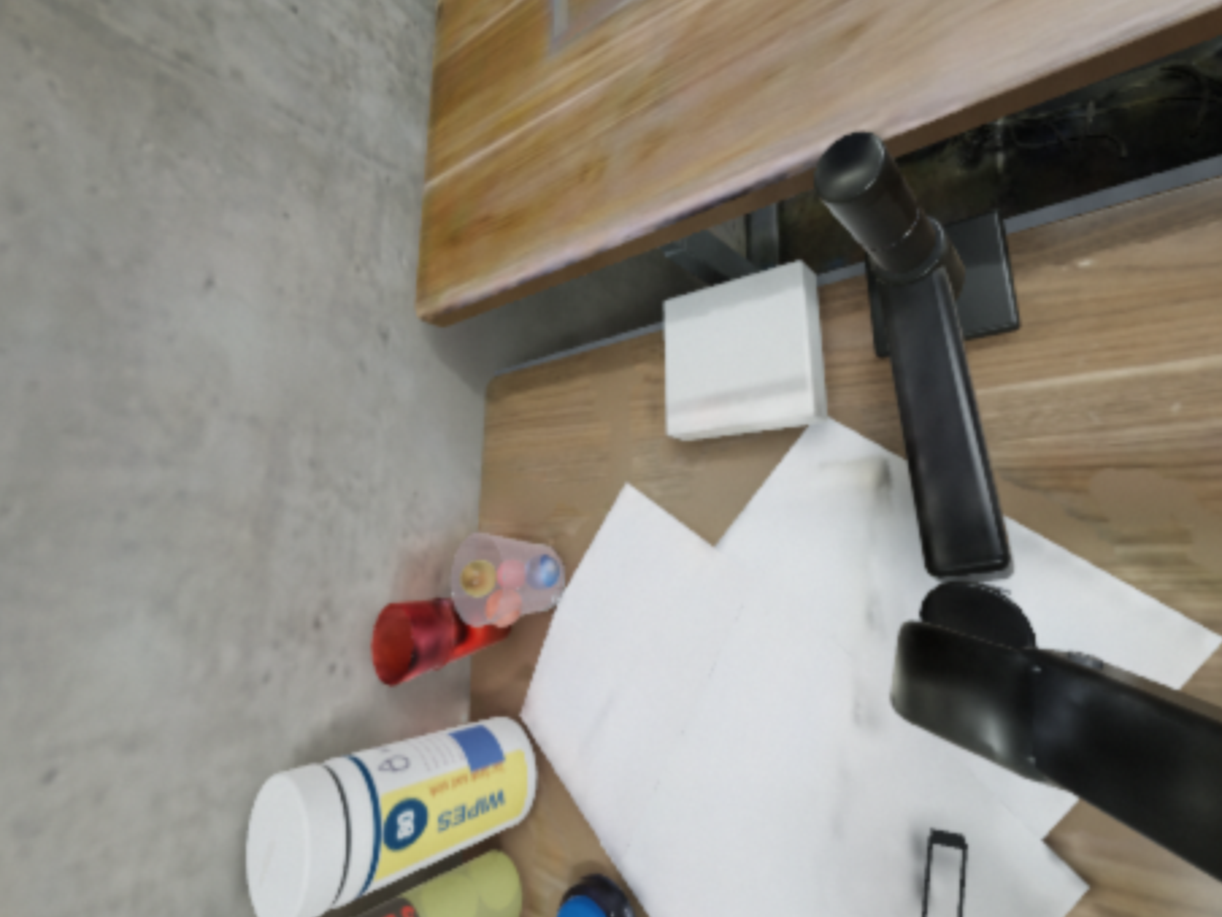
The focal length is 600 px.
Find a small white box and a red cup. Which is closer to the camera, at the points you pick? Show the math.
Small white box: at (750, 331), depth: about 51.4 cm
Red cup: at (436, 634), depth: about 57.9 cm
Comparison: 51.4 < 57.9
Answer: small white box
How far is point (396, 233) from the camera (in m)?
0.698
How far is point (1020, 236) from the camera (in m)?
0.434
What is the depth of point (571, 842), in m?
0.578
